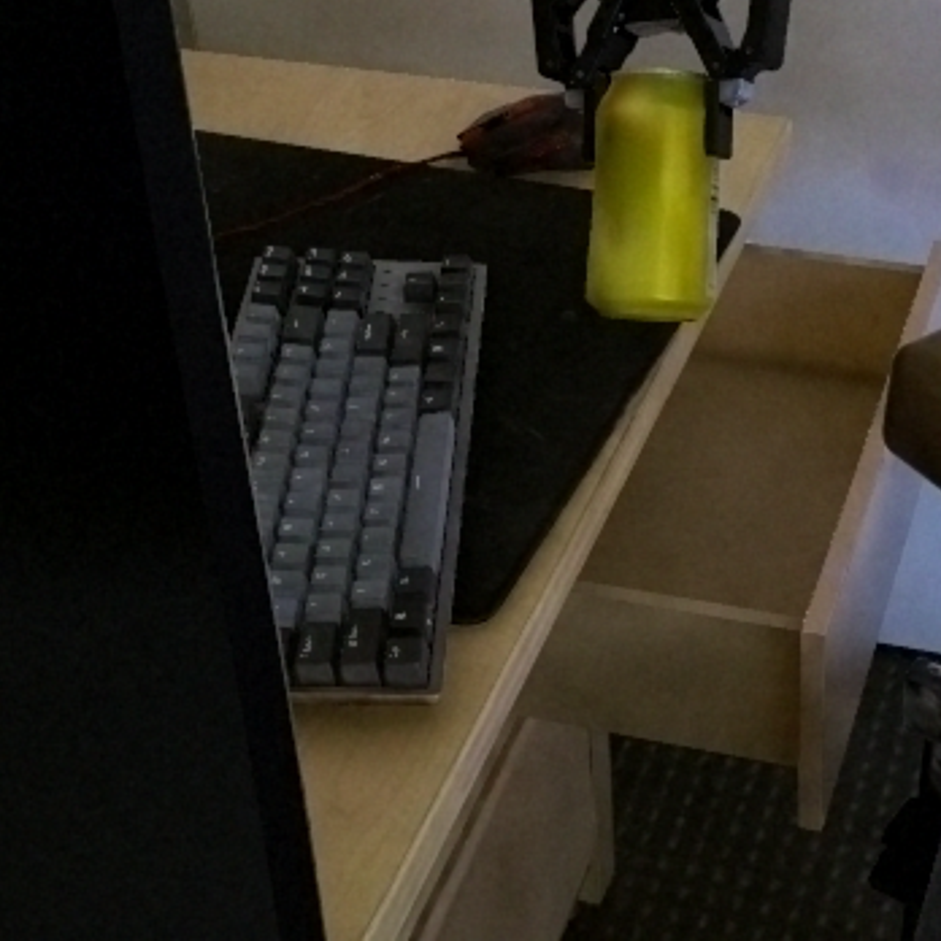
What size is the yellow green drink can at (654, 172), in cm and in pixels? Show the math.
True size ≈ 12.8 cm
Opposite edges: (649, 321), (659, 68)
Size in pixels = √((659 − 649)² + (321 − 68)²) = 253 px
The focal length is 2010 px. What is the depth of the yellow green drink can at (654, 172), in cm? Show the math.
Distance from the camera = focal length × true size ÷ size in pixels = 2010 × 12.8 ÷ 253 = 101.7 cm
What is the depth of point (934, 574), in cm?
196.1
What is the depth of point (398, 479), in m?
0.971
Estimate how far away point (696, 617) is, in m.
1.040
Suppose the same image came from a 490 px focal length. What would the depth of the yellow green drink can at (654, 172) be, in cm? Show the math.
Distance from the camera = focal length × true size ÷ size in pixels = 490 × 12.8 ÷ 253 = 24.8 cm
